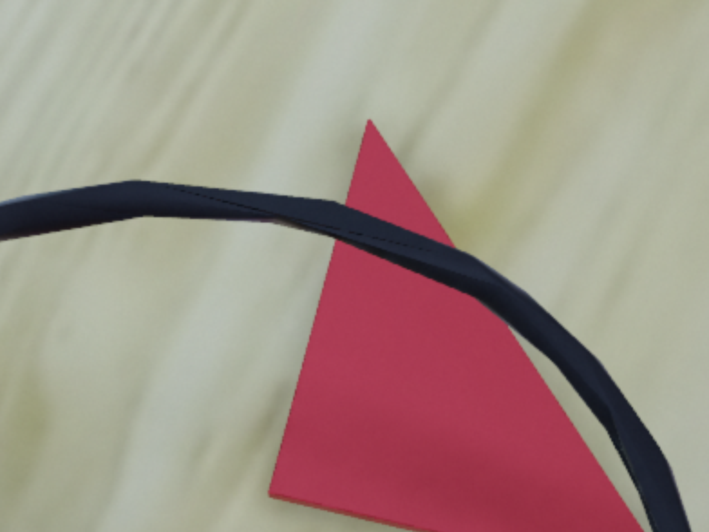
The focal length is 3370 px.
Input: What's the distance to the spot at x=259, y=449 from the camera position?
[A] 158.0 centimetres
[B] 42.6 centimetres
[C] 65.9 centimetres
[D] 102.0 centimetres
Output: [C] 65.9 centimetres
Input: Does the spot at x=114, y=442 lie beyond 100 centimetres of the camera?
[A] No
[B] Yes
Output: [A] No
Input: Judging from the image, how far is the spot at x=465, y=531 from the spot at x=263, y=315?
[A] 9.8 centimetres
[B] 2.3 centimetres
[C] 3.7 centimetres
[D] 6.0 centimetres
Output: [D] 6.0 centimetres
